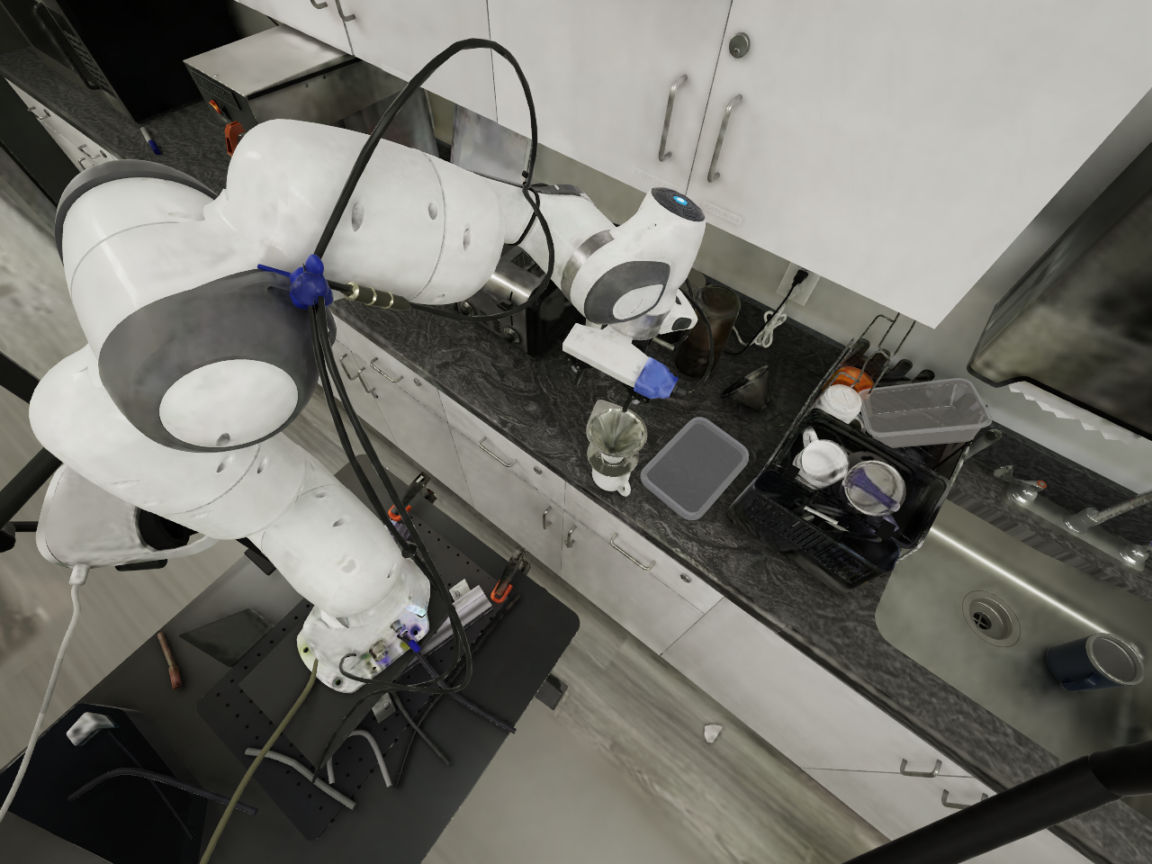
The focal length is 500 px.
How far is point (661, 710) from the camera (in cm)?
159.2
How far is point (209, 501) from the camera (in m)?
0.39
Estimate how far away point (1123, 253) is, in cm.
61.1
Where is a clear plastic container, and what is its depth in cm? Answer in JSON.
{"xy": [886, 408], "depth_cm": 101.1}
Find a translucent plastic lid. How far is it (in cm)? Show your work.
Pixel: (708, 450)
Opposite edges: (667, 443), (723, 491)
Span in the image = √((723 − 667)² + (491 − 443)²) = 74 px
Physical span ≈ 15.1 cm
Distance = focal length × physical span ÷ span in the image = 500 × 15.1 ÷ 74 = 102.0 cm
